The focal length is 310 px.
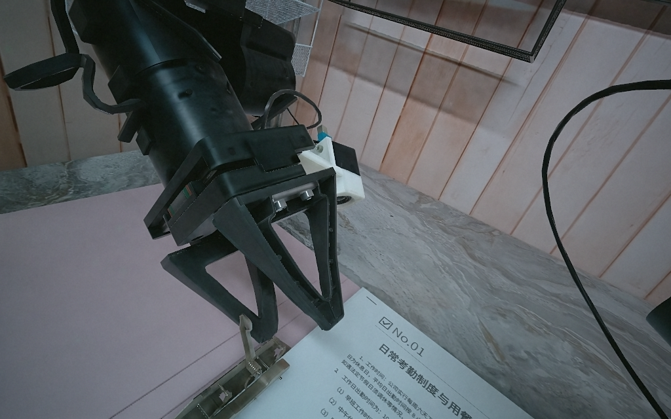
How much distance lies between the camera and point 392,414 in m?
0.219

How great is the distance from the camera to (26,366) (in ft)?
0.625

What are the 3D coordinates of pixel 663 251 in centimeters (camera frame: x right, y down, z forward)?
(49.8, 6.3, 47.8)

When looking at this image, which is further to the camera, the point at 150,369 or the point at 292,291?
the point at 150,369

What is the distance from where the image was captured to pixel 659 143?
44.9 cm

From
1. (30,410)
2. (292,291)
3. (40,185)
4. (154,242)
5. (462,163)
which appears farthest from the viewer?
(462,163)

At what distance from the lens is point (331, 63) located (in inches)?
25.81

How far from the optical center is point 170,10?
0.555ft

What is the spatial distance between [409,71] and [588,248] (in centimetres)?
43.2

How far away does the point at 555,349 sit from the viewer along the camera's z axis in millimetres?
332

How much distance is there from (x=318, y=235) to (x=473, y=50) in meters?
0.514

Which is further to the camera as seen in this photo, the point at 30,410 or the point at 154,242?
the point at 154,242

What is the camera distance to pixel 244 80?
0.213 metres

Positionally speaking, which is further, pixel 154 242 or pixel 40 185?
pixel 40 185

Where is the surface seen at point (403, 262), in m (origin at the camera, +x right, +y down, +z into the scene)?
(0.084, 0.066, 0.390)

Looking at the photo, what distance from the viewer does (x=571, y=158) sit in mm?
504

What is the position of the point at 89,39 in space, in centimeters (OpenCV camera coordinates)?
(-12.6, -8.7, 16.1)

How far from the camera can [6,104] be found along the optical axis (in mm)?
378

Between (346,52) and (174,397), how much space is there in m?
0.627

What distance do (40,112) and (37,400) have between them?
39.0cm

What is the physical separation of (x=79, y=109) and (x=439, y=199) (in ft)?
1.988

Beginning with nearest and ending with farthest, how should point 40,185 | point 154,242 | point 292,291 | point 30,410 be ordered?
point 292,291
point 30,410
point 154,242
point 40,185

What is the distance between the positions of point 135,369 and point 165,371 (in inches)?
0.71
